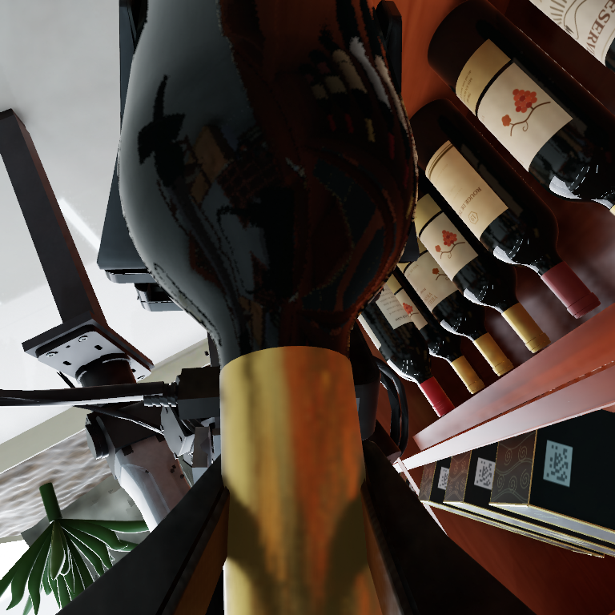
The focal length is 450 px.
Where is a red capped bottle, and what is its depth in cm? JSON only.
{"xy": [388, 314], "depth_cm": 69.6}
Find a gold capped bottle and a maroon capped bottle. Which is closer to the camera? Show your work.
Gold capped bottle: pixel (535, 114), depth ≈ 38.6 cm
Maroon capped bottle: pixel (503, 223), depth ≈ 47.7 cm
Depths: 38.6 < 47.7
Closer to the camera: gold capped bottle
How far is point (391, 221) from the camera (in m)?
0.09
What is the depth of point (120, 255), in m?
0.16
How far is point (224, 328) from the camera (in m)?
0.09
